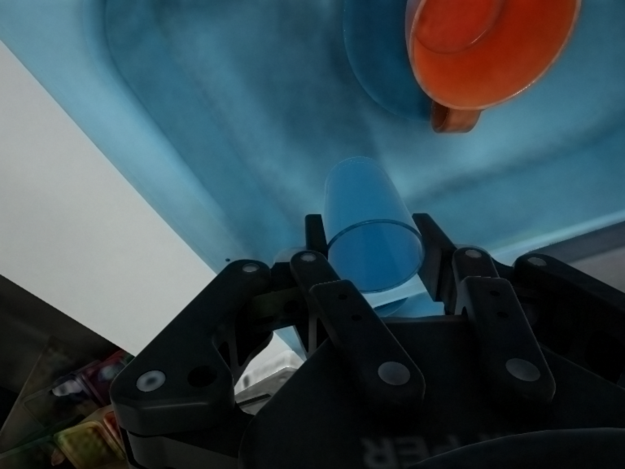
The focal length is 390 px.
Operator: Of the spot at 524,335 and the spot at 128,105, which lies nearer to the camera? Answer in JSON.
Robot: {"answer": "spot at 524,335"}
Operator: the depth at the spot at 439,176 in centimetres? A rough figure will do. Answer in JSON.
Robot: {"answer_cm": 23}
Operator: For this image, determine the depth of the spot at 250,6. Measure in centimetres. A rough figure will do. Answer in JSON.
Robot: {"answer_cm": 17}
